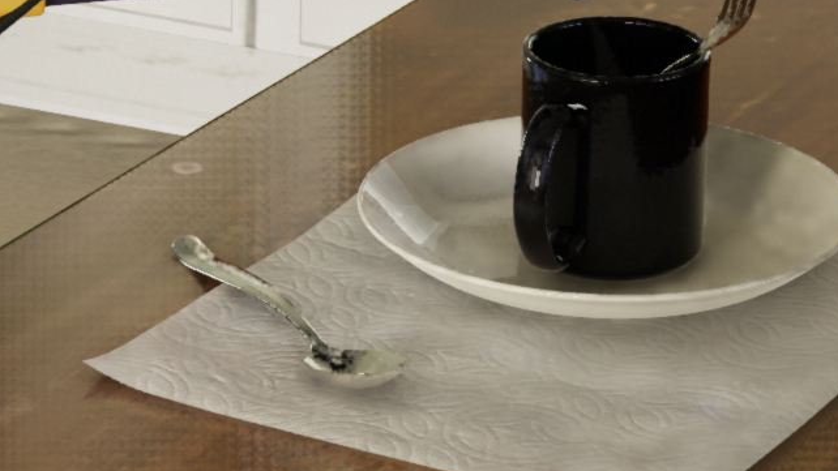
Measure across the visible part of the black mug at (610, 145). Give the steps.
Actual size ≈ 12.3 cm
Edge pixels: (605, 280), (616, 15)
Size in the image = sqrt((616 - 605)^2 + (280 - 15)^2) = 265 px
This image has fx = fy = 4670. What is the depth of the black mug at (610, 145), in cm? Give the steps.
Distance = focal length * actual size / size in the image = 4670 * 12.3 / 265 = 216.8 cm
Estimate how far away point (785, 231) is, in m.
2.078
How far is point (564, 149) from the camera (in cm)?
201.6
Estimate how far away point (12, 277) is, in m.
2.054
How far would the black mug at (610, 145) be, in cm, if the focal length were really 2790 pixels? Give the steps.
Distance = focal length * actual size / size in the image = 2790 * 12.3 / 265 = 129.5 cm
